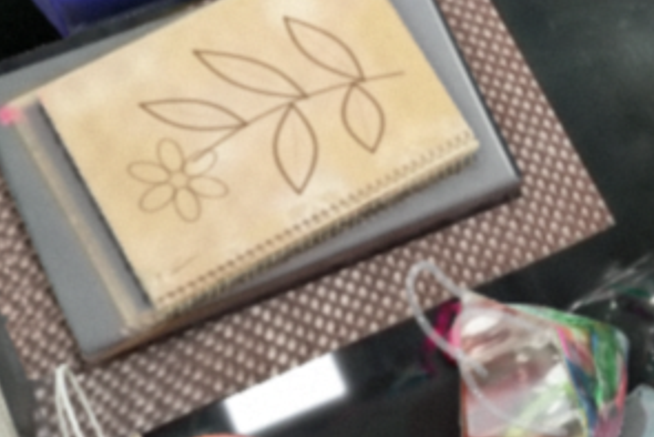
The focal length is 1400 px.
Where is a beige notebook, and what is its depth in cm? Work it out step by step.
Pixel: (298, 85)
Opposite edges: (97, 207), (416, 45)
Apparent size = sqrt((416 - 97)^2 + (207 - 45)^2) = 358 px
Actual size ≈ 27.6 cm
Depth = focal length * actual size / apparent size = 1400 * 27.6 / 358 = 107.9 cm
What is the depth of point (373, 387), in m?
1.043
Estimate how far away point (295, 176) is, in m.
1.045
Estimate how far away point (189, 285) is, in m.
1.012
